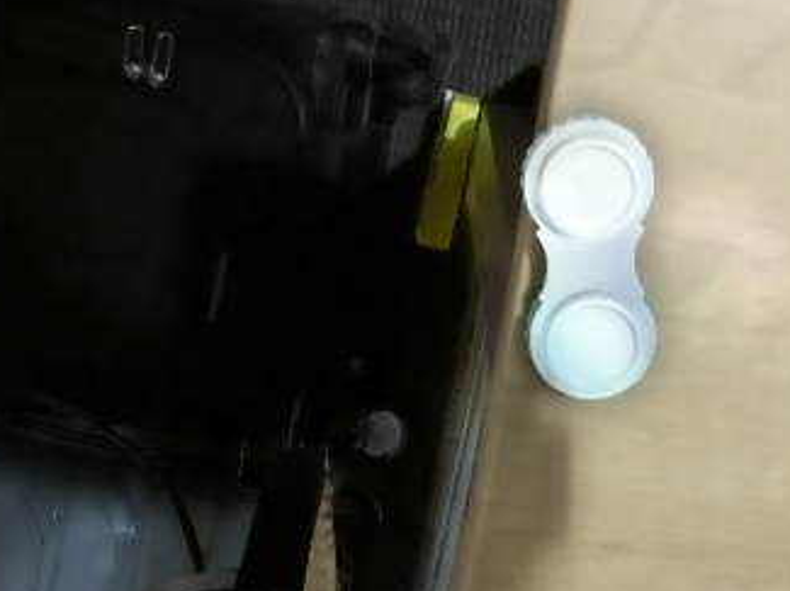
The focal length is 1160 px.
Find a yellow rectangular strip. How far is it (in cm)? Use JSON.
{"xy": [450, 190], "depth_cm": 101.8}
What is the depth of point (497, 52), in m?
1.039
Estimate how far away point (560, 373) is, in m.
0.278
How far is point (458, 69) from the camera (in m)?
1.042
